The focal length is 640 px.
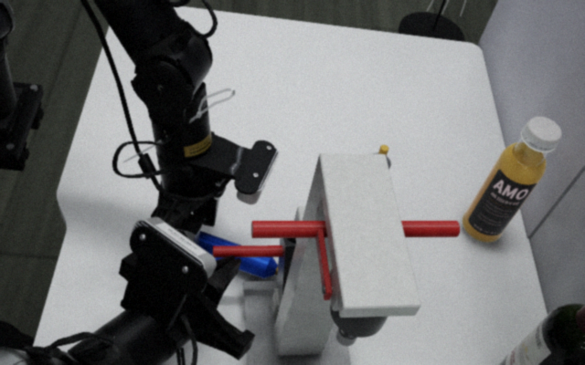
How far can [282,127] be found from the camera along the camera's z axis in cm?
90.5

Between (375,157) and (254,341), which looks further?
(254,341)

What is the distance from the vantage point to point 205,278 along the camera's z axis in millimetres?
514

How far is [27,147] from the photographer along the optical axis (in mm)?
1760

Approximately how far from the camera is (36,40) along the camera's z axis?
2024 mm

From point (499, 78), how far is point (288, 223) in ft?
2.162

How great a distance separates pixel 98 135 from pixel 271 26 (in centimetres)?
34.9

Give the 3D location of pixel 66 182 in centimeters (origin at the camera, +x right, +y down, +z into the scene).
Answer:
(-28.1, -0.1, 79.7)

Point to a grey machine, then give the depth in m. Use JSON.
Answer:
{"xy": [320, 296], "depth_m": 0.581}

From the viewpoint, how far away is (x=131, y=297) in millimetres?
543

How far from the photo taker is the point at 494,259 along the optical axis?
2.667ft

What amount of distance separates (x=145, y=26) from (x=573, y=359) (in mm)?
474

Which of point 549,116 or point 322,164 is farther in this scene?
point 549,116

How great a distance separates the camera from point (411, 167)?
0.891 meters

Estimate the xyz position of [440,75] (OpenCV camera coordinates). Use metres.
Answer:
(0.235, -0.171, 1.021)

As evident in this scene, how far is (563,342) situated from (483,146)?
415 mm

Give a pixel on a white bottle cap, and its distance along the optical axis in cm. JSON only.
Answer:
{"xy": [544, 127], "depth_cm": 69.5}

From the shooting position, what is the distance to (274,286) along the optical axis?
730 mm

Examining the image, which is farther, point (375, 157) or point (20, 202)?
point (20, 202)
